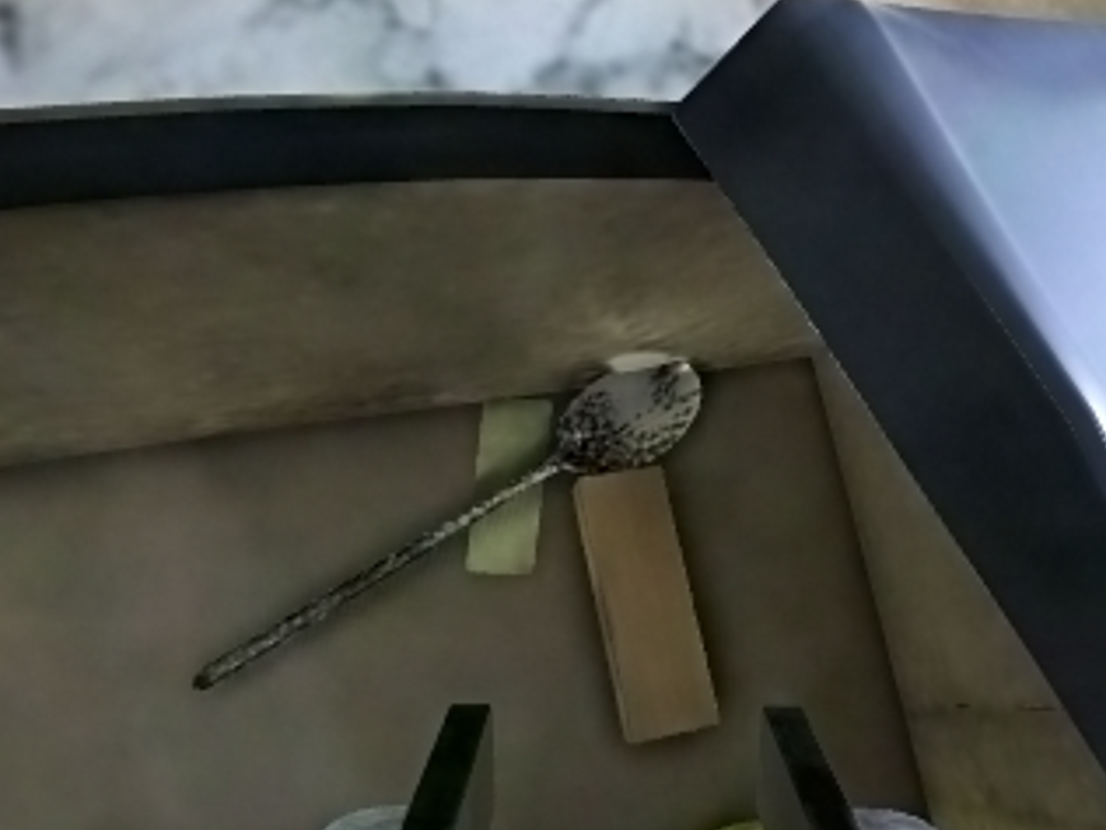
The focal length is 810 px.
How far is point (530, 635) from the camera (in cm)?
23.6
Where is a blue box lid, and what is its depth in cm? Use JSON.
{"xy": [1051, 288], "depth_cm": 12.5}
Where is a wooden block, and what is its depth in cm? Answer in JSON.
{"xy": [628, 618], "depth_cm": 22.7}
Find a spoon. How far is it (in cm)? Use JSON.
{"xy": [603, 439], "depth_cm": 25.2}
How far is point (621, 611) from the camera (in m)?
0.227
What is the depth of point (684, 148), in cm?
15.7
